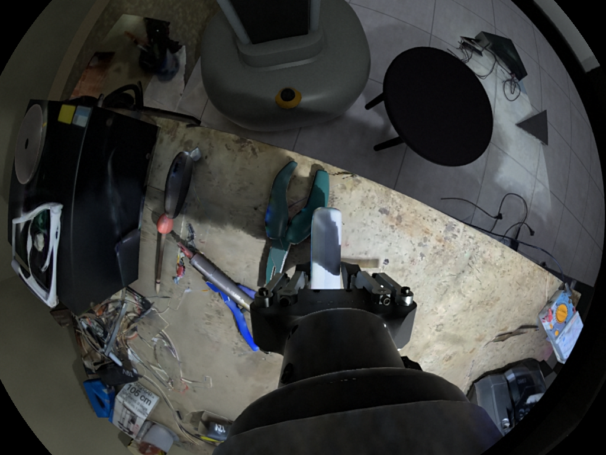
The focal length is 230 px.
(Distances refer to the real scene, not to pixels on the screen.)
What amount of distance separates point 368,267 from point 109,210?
1.034ft

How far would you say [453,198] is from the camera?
83.9 centimetres

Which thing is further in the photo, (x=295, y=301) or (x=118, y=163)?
(x=118, y=163)

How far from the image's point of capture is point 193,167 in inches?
10.29

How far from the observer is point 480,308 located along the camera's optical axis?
0.277 m

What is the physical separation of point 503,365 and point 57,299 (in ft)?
2.480

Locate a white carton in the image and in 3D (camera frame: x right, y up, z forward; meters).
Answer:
(130,411), at (-0.338, -0.360, 0.264)

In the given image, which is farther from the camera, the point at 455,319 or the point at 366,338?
the point at 455,319

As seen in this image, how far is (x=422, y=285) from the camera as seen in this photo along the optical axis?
0.898 ft

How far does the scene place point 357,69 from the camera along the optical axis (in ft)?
1.832

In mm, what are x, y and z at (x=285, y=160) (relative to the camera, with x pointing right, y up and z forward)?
(-20, 75, 257)

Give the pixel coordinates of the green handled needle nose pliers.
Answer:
(321, 190)

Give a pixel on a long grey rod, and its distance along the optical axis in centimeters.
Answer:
(200,267), 24.7 centimeters

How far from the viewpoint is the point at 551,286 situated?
267 millimetres

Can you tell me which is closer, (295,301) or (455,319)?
(295,301)

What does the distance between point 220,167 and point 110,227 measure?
15.4 cm

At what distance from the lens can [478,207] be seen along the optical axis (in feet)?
2.753

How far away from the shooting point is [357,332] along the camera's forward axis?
0.238 ft

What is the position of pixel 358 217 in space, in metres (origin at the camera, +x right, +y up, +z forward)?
(0.064, 0.012, 0.263)

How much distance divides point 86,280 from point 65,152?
5.43 inches
